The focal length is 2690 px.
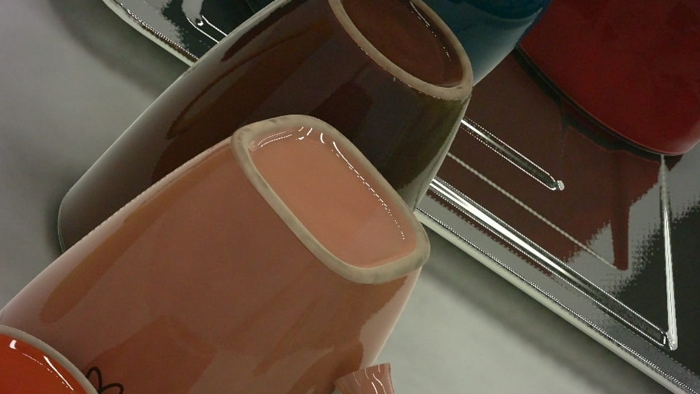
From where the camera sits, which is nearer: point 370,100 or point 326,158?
point 326,158

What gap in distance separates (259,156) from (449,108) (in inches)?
3.28

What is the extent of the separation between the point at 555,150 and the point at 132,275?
0.325 m

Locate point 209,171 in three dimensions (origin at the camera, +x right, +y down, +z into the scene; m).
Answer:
(-0.027, -0.005, 0.513)

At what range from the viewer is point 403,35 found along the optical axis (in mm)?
600

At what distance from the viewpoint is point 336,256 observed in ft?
1.673

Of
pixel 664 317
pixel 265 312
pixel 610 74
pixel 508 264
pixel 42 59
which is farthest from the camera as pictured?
pixel 610 74

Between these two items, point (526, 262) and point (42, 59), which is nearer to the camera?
point (42, 59)

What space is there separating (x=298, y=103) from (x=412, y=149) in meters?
0.028

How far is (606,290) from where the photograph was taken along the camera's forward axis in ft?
2.546

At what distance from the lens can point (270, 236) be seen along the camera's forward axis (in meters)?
0.506

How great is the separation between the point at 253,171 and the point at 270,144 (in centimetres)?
1.6

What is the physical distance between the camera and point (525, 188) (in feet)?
2.602

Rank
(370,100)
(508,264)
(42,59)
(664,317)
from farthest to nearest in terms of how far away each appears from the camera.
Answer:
(664,317) → (508,264) → (42,59) → (370,100)

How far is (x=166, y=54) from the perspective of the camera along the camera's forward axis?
71.6cm

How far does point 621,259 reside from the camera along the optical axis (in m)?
0.799

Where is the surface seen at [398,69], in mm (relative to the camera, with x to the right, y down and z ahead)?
(10, -28, 581)

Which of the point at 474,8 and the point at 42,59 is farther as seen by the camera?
the point at 474,8

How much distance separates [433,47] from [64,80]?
11.3cm

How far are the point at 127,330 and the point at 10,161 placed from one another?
0.127 metres

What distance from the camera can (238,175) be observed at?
0.509 meters

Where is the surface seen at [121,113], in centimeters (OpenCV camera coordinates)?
(-5.8, -2.1, 67.9)

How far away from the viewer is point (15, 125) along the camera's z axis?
64.4 centimetres
